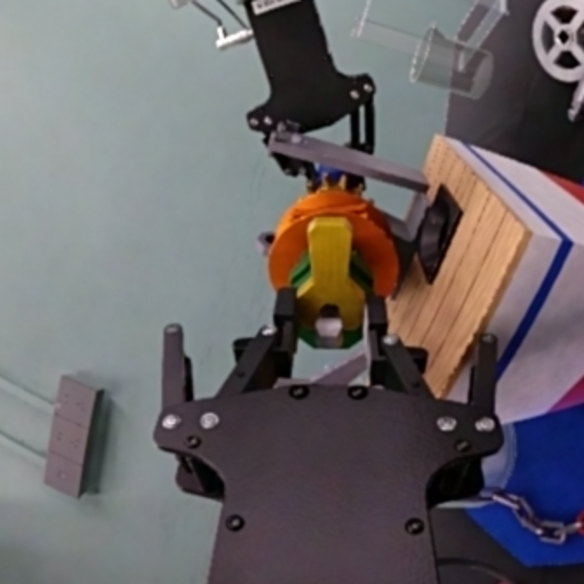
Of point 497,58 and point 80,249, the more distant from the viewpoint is point 80,249.
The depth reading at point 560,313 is 13.2 centimetres.
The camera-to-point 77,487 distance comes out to 75.3 centimetres.
